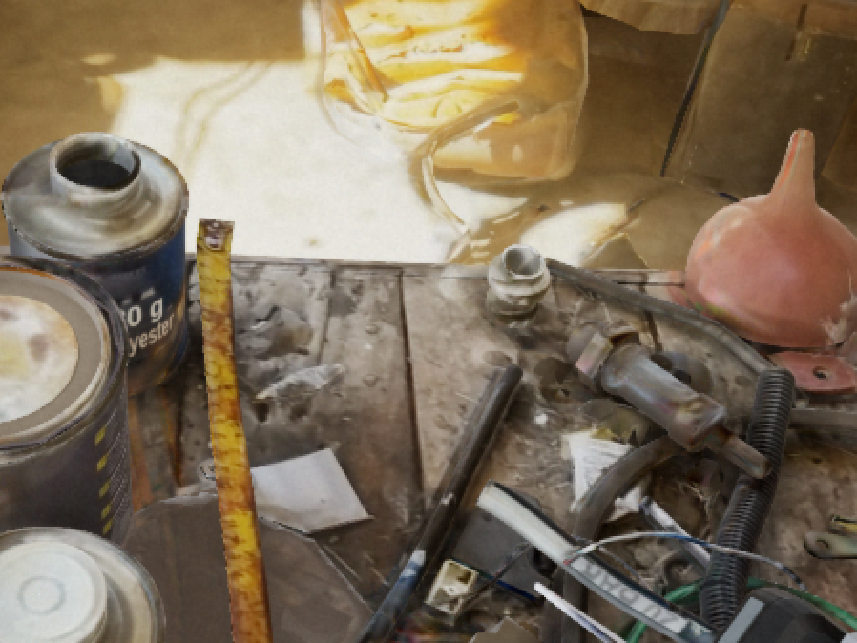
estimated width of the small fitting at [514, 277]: 3 centimeters.
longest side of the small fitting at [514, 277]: 4 centimeters.
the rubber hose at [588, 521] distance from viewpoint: 65 centimeters.
